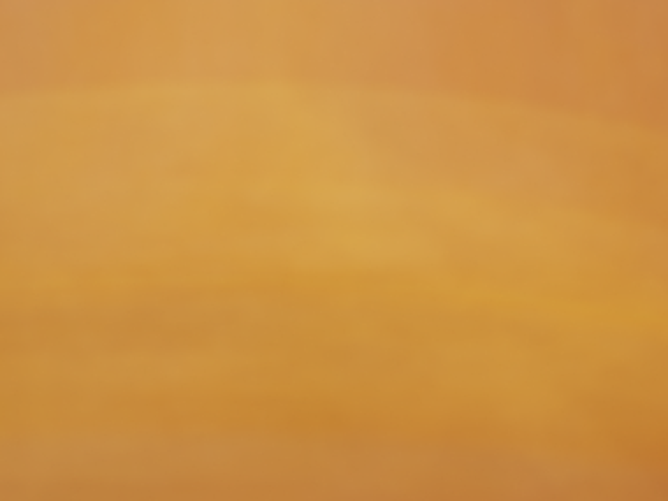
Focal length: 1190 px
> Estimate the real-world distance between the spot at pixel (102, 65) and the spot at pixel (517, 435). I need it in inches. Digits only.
0.5
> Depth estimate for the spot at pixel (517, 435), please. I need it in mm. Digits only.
27
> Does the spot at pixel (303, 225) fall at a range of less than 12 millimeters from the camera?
No
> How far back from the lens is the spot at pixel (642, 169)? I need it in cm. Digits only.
3.0
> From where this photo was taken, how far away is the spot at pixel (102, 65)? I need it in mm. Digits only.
30
